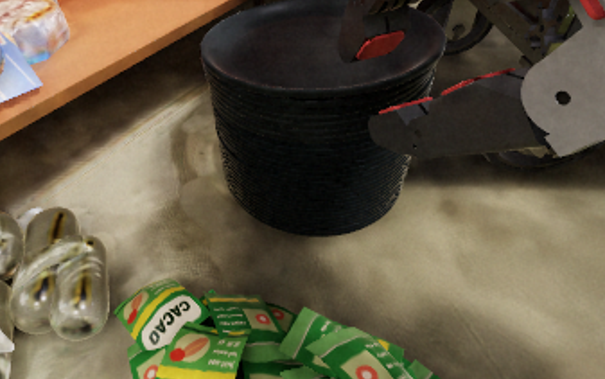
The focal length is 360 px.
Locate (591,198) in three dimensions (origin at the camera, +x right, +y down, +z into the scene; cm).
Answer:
(34.7, -0.3, 57.3)

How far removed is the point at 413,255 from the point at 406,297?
0.055m

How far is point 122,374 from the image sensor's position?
37.8 cm

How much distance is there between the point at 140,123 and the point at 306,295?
0.444 meters

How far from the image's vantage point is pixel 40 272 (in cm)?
36.1

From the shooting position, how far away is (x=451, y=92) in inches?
8.84

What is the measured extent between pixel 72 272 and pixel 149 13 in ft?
1.329

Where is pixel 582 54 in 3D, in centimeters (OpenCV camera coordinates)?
(10.0, -5.4, 15.8)

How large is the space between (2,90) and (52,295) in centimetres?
23.5

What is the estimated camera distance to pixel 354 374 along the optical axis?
0.303 metres

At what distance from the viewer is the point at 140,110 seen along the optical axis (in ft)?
2.190

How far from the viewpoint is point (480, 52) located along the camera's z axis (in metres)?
0.821

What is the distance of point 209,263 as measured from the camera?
46.6cm

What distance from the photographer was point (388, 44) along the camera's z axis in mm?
297

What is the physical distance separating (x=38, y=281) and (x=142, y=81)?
52.7 centimetres

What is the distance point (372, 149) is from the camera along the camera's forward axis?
0.388 m

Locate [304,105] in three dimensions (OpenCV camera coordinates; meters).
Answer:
(-0.004, -0.079, 0.324)
